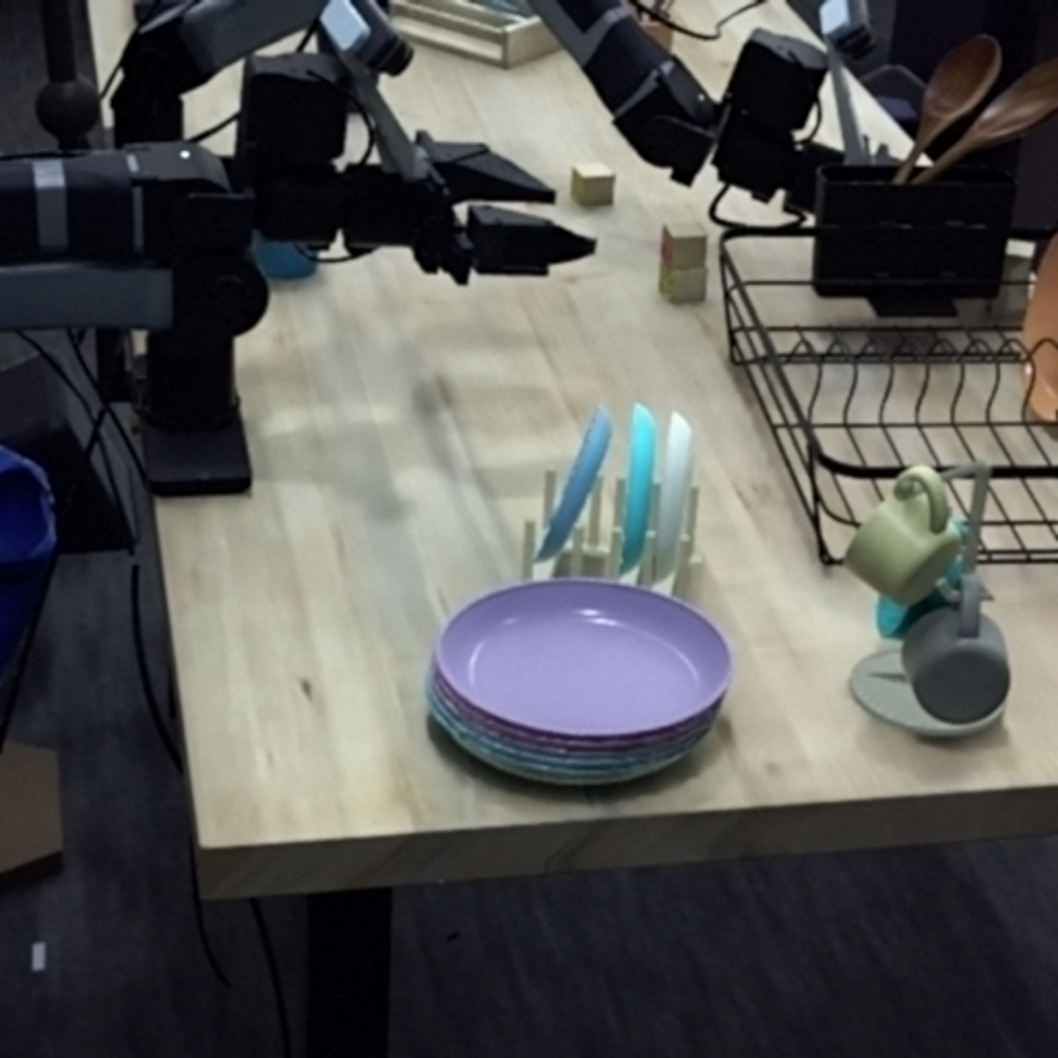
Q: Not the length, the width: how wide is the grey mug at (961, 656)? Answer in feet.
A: 0.2 feet
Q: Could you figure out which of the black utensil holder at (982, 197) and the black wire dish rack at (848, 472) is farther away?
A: the black utensil holder
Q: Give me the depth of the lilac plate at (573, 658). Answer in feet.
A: 4.9 feet
